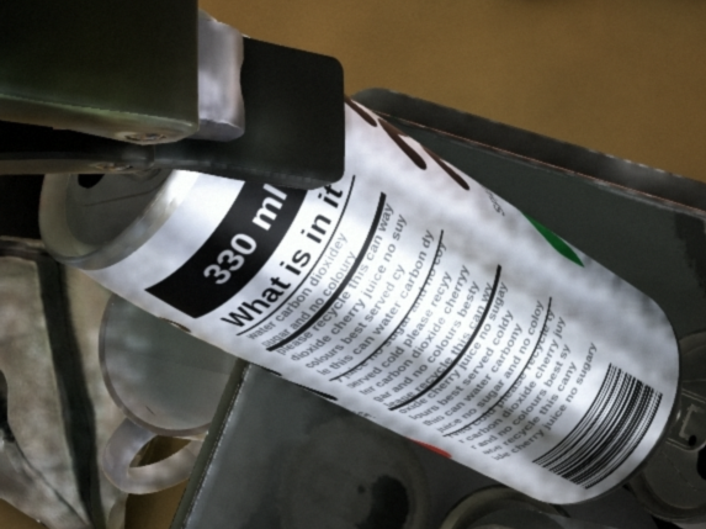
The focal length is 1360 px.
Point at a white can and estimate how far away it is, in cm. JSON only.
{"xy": [535, 396], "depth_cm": 29.1}
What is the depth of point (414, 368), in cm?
27.4
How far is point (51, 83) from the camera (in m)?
0.164
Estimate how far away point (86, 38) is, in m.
0.167
